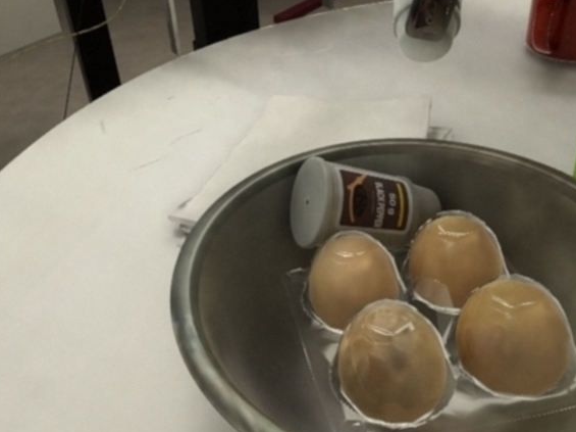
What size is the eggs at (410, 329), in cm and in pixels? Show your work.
Real size: about 9.9 cm
Edges: (305, 352), (555, 298)
Size in pixels = sqrt((555 - 305)^2 + (352 - 298)^2) = 256 px
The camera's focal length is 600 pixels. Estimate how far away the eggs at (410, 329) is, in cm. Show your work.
Depth = focal length * real size / size in pixels = 600 * 9.9 / 256 = 23.2 cm
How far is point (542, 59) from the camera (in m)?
0.551
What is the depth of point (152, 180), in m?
0.452
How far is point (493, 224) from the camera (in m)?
0.305
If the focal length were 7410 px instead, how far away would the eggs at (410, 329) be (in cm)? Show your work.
Depth = focal length * real size / size in pixels = 7410 * 9.9 / 256 = 286.6 cm
